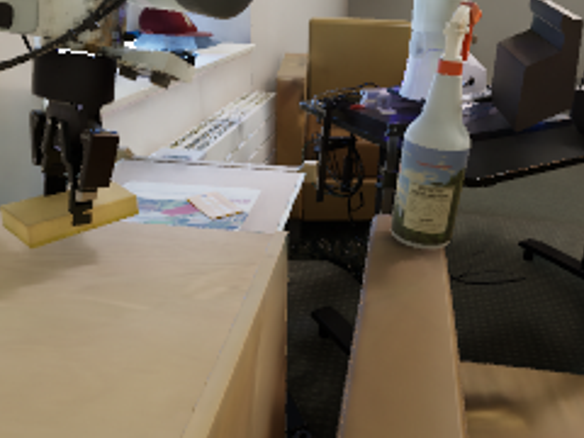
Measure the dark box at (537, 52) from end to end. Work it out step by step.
Physical size ~ 26.6 cm
Edges: (527, 128), (545, 0)
Size in the image = sqrt((545 - 527)**2 + (128 - 0)**2) = 129 px
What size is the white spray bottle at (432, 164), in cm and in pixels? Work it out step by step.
Physical size ~ 22.6 cm
Edges: (419, 247), (448, 75)
Size in the image = sqrt((448 - 419)**2 + (247 - 75)**2) = 174 px
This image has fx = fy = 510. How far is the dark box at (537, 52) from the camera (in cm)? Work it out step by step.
Depth = focal length * physical size / size in the image = 510 * 26.6 / 129 = 105.2 cm
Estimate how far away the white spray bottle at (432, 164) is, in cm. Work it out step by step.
Depth = focal length * physical size / size in the image = 510 * 22.6 / 174 = 66.2 cm
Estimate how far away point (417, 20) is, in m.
1.057
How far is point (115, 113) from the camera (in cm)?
109.6
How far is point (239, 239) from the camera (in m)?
0.613
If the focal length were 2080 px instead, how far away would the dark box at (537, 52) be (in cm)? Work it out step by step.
Depth = focal length * physical size / size in the image = 2080 * 26.6 / 129 = 428.9 cm
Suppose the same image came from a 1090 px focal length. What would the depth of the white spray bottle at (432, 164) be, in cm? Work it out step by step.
Depth = focal length * physical size / size in the image = 1090 * 22.6 / 174 = 141.6 cm
